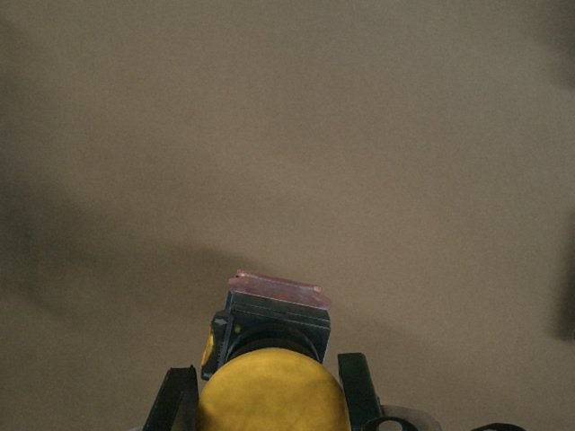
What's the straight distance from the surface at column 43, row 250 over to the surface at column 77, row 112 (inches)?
~2.6in
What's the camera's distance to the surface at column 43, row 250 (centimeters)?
~27.4cm
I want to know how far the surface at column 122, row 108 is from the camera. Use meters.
~0.261m
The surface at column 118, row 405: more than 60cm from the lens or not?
No
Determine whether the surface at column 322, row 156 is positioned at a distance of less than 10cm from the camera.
No
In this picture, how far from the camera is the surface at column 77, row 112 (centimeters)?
~26.2cm
